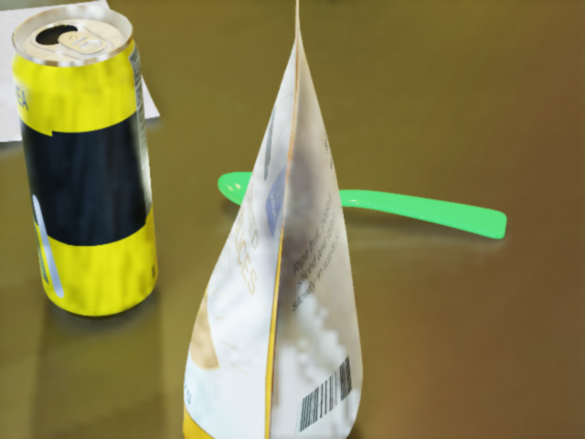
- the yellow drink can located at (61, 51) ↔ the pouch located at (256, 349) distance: 173 millimeters.
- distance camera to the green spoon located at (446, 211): 732 millimeters.
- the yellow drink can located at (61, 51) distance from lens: 602 millimeters.
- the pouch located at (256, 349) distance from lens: 516 millimeters.
